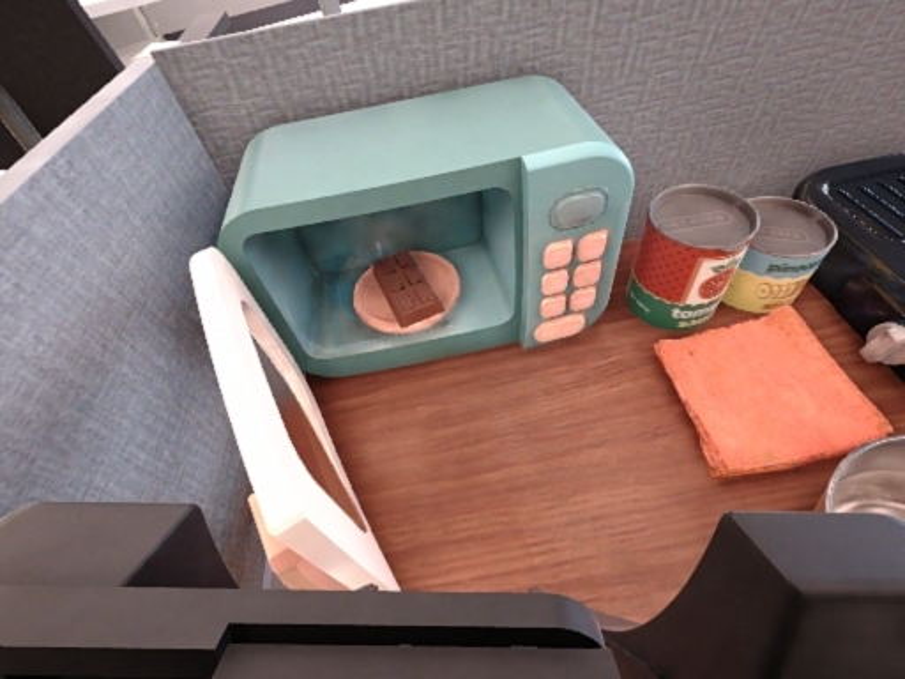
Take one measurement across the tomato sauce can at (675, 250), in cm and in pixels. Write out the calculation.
Physical span ≈ 6.5 cm
Endpoints: (641, 232), (731, 279)
Span in pixels = √((731 - 641)² + (279 - 232)²) = 102 px
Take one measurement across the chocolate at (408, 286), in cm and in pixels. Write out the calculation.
Physical span ≈ 3.3 cm
Endpoints: (385, 298), (425, 278)
Span in pixels = √((425 - 385)² + (298 - 278)²) = 45 px
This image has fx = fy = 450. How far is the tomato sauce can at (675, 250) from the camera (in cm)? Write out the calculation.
Depth = focal length · physical span / span in pixels = 450 · 6.5 / 102 = 28.7 cm
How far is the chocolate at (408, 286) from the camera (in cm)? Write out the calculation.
Depth = focal length · physical span / span in pixels = 450 · 3.3 / 45 = 33.0 cm
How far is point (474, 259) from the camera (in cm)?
36.9
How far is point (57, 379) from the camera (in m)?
0.191
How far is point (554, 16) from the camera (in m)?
0.264
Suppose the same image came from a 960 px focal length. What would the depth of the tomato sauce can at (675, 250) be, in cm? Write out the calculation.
Depth = focal length · physical span / span in pixels = 960 · 6.5 / 102 = 61.2 cm
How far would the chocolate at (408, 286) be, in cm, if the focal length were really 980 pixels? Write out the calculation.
Depth = focal length · physical span / span in pixels = 980 · 3.3 / 45 = 71.9 cm
